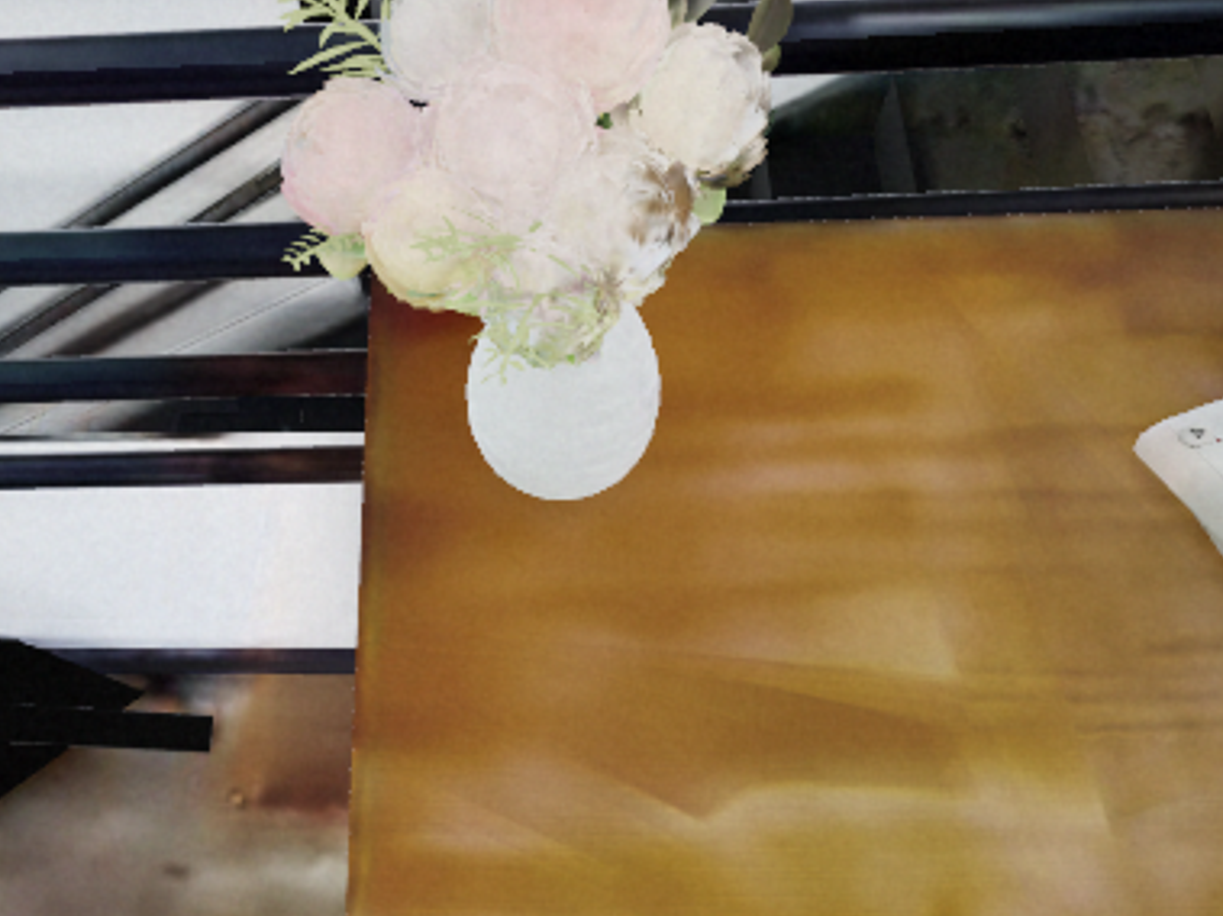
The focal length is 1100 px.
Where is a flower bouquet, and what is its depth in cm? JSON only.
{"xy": [524, 146], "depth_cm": 34.8}
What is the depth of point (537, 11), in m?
0.35
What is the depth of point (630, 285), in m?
0.36
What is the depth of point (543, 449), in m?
0.56
